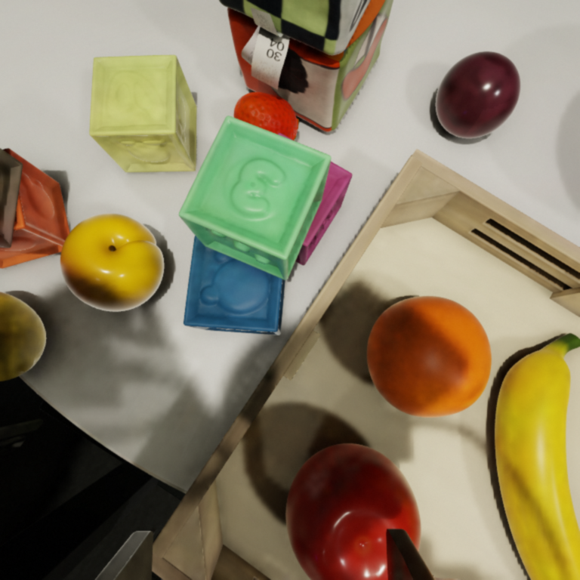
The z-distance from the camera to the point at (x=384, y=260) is 11 inches.
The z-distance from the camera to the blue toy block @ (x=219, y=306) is 9 inches.
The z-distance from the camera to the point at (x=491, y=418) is 10 inches.
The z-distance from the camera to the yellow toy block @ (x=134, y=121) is 10 inches.
